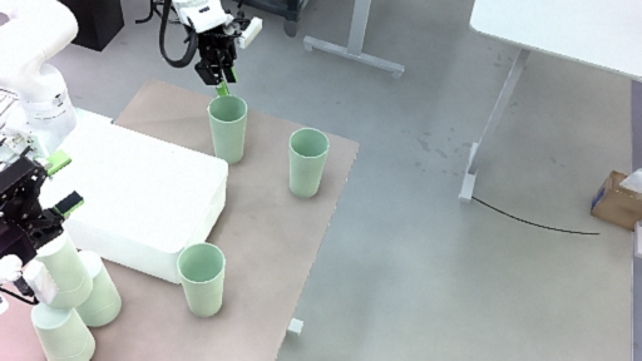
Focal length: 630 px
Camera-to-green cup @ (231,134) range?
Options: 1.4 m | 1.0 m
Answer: 1.4 m
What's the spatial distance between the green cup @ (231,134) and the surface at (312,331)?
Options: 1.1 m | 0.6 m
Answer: 1.1 m
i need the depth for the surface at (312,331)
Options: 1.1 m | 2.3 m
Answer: 2.3 m
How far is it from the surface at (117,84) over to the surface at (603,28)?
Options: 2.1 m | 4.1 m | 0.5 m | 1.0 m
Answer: 2.1 m
